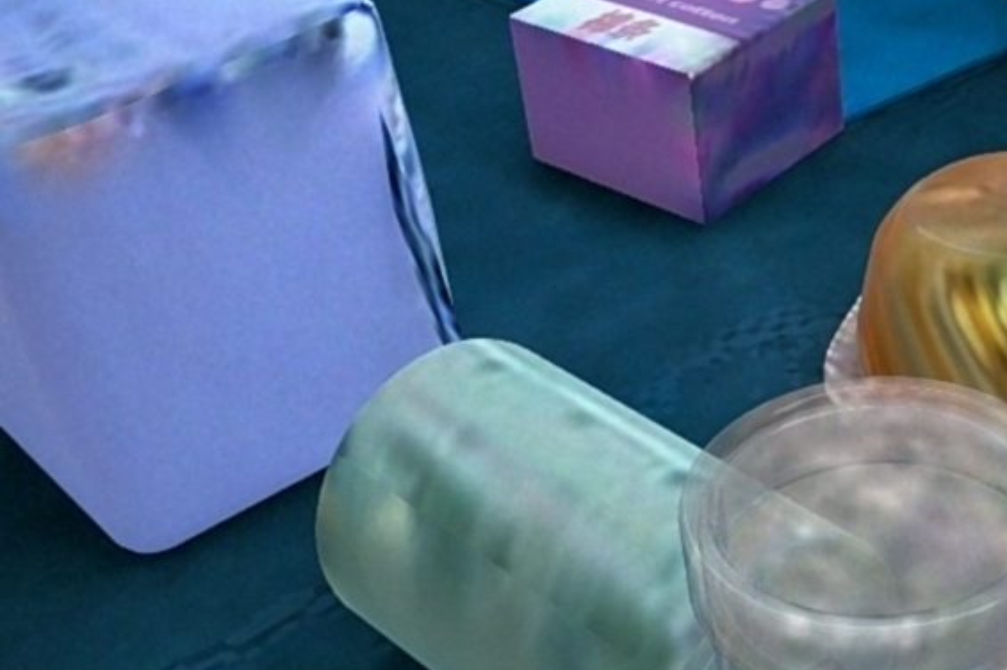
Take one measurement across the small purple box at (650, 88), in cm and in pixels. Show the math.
Physical size ≈ 9.2 cm
Edge pixels: (522, 97), (840, 76)
Apparent size = √((840 - 522)² + (97 - 76)²) = 319 px
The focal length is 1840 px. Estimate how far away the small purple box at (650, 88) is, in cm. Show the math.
Depth = focal length × physical size / apparent size = 1840 × 9.2 / 319 = 53.1 cm
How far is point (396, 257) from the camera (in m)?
0.421
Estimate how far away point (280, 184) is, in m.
0.396
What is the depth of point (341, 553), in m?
0.359
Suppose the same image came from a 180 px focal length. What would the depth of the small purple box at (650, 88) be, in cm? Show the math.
Depth = focal length × physical size / apparent size = 180 × 9.2 / 319 = 5.2 cm
